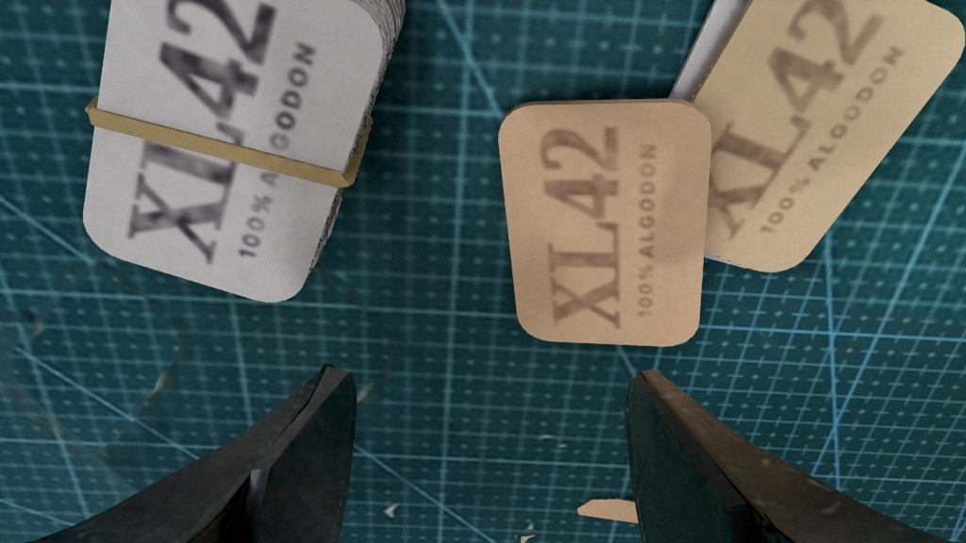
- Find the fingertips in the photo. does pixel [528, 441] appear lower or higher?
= lower
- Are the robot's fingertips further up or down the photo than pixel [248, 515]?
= up
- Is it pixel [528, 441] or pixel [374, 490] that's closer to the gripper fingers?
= pixel [528, 441]
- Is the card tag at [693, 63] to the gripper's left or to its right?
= right
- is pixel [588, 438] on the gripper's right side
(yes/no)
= yes
